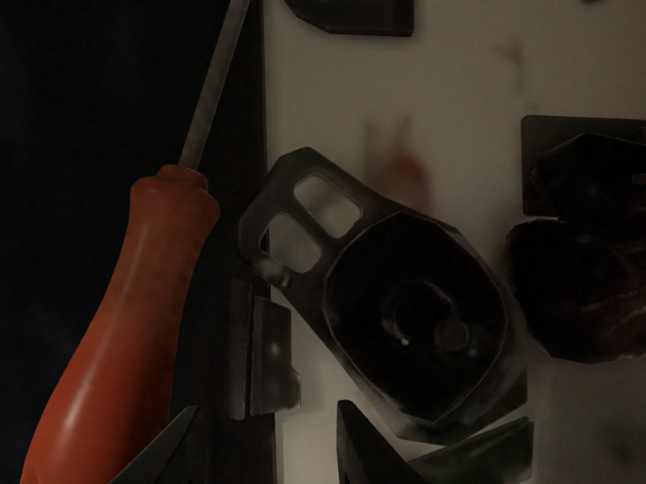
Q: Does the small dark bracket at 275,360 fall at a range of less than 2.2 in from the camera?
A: no
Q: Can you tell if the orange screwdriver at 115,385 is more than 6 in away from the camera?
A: no
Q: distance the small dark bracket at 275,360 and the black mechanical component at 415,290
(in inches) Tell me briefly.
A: Around 1.7 in, point to point.
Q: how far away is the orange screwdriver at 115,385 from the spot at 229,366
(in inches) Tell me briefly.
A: About 1.2 in.
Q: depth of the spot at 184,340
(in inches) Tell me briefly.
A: Looks like 5.5 in.
